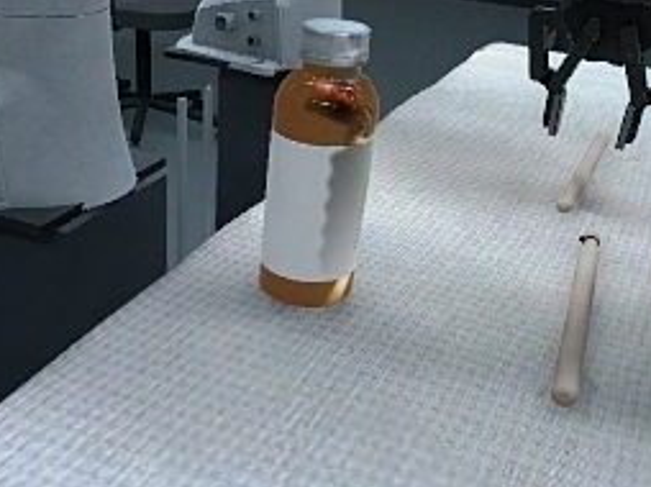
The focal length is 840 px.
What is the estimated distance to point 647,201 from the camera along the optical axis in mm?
766

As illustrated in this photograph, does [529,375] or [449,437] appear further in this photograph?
[529,375]

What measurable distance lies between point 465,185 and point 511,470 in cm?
38.4

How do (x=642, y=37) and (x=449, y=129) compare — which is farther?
(x=449, y=129)

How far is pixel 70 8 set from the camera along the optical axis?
1.950ft

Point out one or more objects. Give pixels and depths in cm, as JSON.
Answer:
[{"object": "wooden drumstick", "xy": [567, 357], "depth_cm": 48.7}, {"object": "amber bottle", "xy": [311, 272], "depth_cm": 52.5}]

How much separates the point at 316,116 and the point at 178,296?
0.483 ft

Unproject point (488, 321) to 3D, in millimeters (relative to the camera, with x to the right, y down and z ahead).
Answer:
(105, 51, 542)

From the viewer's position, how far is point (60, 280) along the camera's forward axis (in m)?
0.63

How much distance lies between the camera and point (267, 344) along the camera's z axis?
19.45 inches

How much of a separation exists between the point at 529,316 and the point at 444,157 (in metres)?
0.29

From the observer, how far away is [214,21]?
3.459 ft

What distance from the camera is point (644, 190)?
789 mm

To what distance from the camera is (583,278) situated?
1.908 feet

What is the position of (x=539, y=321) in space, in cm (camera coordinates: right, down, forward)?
(14.0, 5.2, 55.2)

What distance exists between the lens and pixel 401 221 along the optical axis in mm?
673

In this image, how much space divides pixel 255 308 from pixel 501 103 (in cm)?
57.7

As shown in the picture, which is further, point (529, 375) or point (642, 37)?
point (642, 37)
